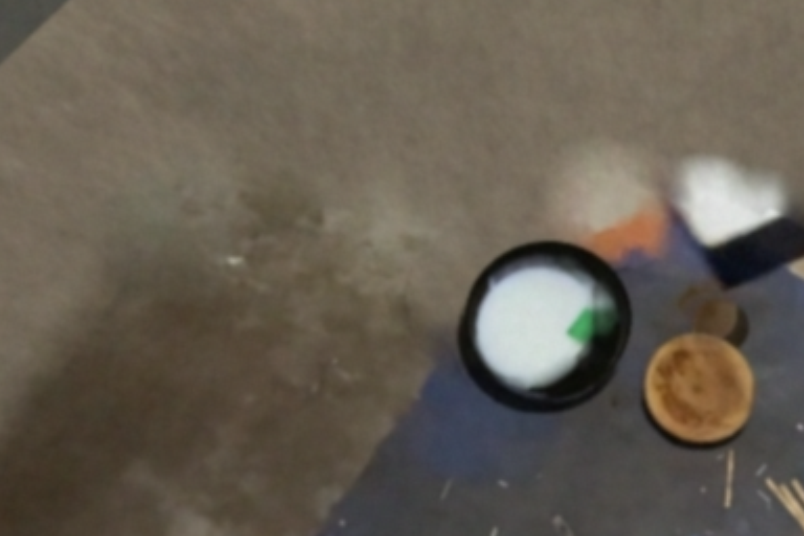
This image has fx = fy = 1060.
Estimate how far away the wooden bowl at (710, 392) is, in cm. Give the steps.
True span ≈ 23.4 cm
Edge pixels: (643, 387), (755, 387)
Span in pixels = 755 − 643 = 112 px
Distance = focal length × true span ÷ span in pixels = 1060 × 23.4 ÷ 112 = 221.5 cm
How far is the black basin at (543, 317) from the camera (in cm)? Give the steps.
True span ≈ 35.7 cm
Edge pixels: (491, 376), (605, 261)
Span in pixels = √((605 − 491)² + (376 − 261)²) = 162 px
Distance = focal length × true span ÷ span in pixels = 1060 × 35.7 ÷ 162 = 233.6 cm
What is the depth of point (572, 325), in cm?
235.8
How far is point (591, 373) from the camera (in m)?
2.297
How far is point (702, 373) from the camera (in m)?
2.250
